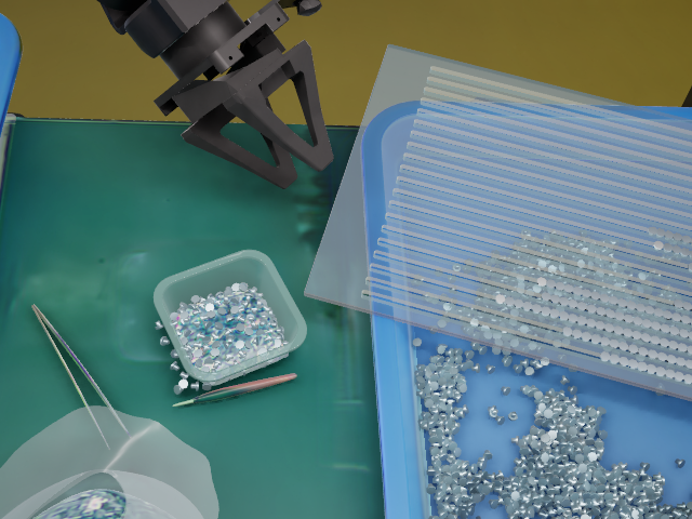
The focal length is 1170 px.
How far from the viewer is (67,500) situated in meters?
0.681

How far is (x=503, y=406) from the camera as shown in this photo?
0.752 meters

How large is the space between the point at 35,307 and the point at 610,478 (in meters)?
0.382

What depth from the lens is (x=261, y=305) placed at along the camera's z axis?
0.769 meters

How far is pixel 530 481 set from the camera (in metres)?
0.717

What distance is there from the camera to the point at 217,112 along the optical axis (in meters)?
0.787

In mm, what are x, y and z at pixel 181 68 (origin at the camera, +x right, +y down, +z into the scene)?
(-105, -122, 744)

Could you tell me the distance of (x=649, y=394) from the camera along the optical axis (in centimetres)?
76.6

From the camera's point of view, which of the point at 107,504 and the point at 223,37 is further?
the point at 223,37

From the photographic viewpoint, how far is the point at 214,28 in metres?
0.734

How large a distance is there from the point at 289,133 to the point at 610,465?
0.290 metres

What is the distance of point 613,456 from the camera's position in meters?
0.739

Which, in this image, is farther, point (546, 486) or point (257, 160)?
point (257, 160)

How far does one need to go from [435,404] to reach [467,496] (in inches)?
2.54

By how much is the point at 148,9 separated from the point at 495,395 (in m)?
0.328

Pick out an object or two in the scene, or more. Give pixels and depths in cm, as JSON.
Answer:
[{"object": "thin tapered stick", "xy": [243, 387], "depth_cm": 73.8}, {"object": "clear grooved sorting plate", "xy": [433, 83], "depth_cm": 85.5}, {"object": "small translucent box", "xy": [253, 270], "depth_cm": 77.3}, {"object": "tweezers", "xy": [96, 387], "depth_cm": 72.8}]

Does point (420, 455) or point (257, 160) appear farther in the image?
point (257, 160)

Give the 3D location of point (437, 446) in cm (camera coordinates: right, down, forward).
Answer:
(5.7, 11.6, 72.8)
